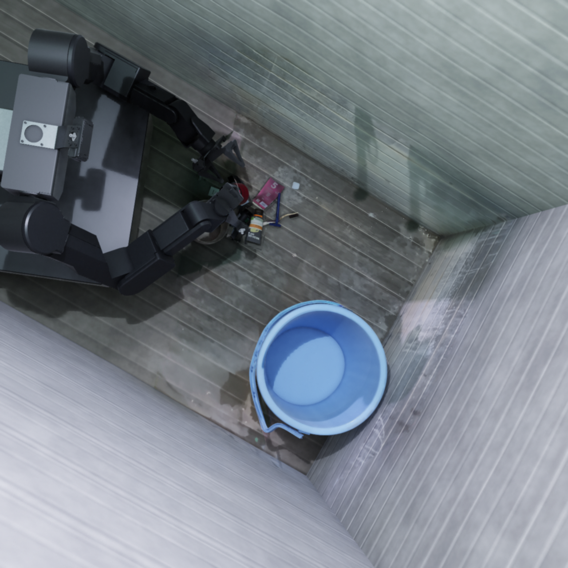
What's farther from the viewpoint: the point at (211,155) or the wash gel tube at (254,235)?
It's the wash gel tube at (254,235).
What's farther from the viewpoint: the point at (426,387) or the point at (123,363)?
It's the point at (123,363).
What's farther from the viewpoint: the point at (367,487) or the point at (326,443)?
It's the point at (326,443).
